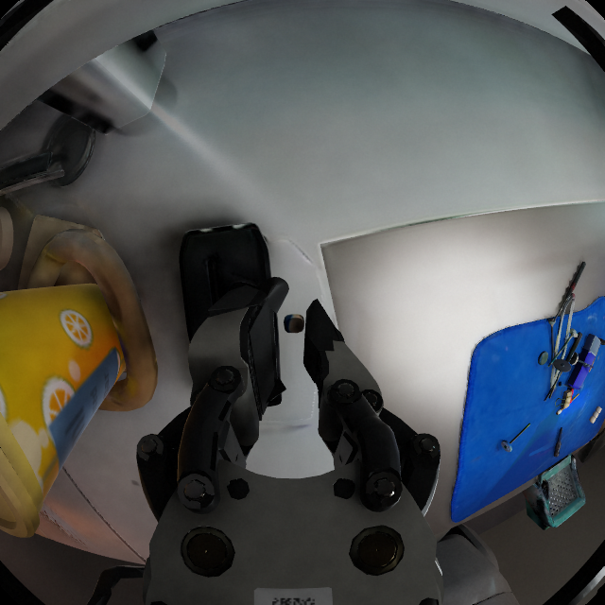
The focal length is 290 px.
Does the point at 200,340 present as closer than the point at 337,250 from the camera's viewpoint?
Yes

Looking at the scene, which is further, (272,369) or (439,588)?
(272,369)

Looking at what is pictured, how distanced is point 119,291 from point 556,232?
334 mm

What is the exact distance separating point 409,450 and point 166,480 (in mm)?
71

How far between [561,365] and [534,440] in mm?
105

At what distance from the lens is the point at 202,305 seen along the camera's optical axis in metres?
0.16

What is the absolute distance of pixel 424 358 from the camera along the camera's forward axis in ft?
0.63

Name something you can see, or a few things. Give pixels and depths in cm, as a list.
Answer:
- brown cup holder [48,262]: 13.1 cm
- green box [561,489]: 22.2 cm

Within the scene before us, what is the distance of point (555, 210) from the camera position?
17.3 cm

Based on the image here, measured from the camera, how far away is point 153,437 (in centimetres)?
7.2

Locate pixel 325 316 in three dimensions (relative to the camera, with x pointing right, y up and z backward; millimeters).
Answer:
(10, -6, -119)

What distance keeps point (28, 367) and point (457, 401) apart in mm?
269

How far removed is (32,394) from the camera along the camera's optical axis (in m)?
0.06

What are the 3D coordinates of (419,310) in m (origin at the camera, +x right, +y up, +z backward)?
(0.080, -0.005, -0.184)

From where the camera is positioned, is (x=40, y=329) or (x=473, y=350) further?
(x=473, y=350)

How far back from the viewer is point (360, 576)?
4.2 cm

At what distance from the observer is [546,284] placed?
7.35 inches

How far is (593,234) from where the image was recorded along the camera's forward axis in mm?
180
